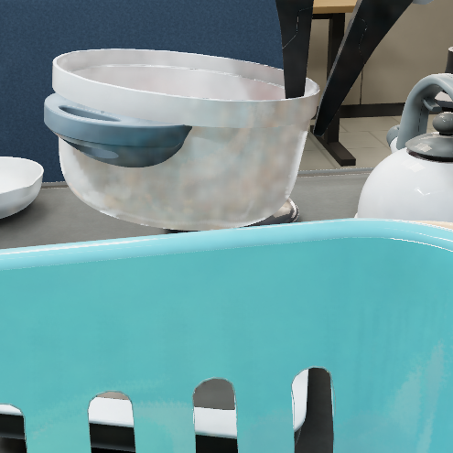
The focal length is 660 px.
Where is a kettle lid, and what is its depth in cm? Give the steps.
Pixel: (445, 140)
Endpoints: (435, 116), (435, 161)
Apparent size = 161 - 116 = 45 px
Real size ≈ 3.4 cm
Distance = focal length * real size / apparent size = 660 * 3.4 / 45 = 49.9 cm
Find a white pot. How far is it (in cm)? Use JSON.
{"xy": [114, 123], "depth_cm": 23.1}
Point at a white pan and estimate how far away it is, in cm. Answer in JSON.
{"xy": [3, 188], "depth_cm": 63.0}
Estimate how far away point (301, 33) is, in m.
0.27
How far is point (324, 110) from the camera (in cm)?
27.6
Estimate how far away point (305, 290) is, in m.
0.21
